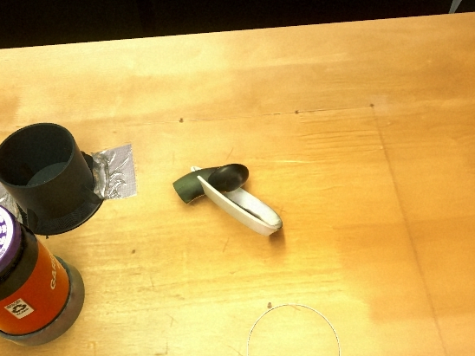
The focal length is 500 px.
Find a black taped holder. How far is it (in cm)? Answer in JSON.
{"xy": [56, 190], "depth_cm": 48.3}
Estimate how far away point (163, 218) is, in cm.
51.5
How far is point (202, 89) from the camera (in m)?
0.614
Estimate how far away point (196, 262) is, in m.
0.485
